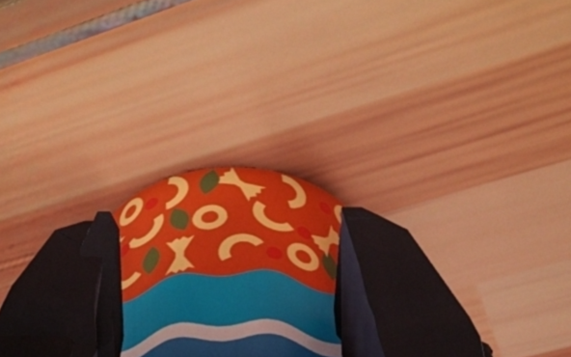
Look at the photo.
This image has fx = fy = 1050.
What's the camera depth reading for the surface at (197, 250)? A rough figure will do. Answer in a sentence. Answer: The image puts the surface at (197, 250) at a depth of 20 centimeters.
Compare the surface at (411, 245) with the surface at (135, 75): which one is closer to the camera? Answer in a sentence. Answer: Looking at the surface at (411, 245) and the surface at (135, 75), the camera sits closer to the surface at (411, 245).
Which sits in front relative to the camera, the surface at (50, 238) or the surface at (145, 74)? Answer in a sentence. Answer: Of the surface at (50, 238) and the surface at (145, 74), nearest the camera position is the surface at (50, 238).
